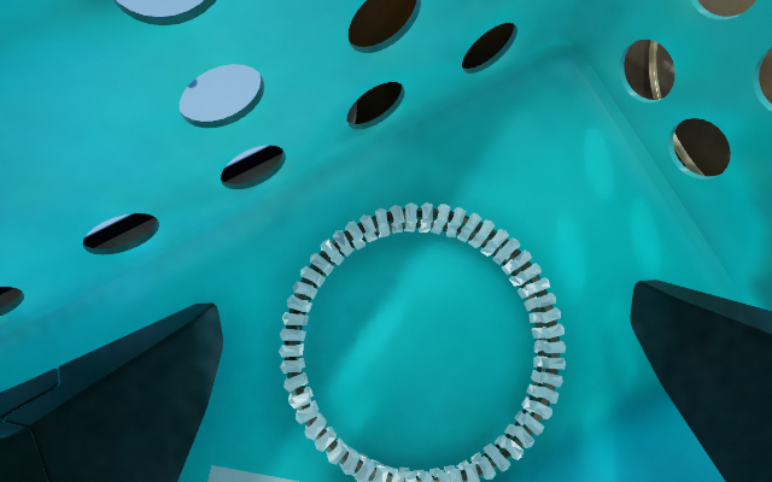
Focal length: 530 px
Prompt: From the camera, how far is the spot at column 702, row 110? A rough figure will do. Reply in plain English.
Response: Approximately 5 inches.

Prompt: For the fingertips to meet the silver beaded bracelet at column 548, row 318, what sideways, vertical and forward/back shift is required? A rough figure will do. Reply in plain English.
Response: It needs 1 inch to the right, 0 inches down and 0 inches forward.

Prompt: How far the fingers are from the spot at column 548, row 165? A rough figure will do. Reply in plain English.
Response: approx 2 inches

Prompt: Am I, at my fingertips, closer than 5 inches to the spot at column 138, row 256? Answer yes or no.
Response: yes

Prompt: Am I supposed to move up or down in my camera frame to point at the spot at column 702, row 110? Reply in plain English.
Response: The gripper should go up.

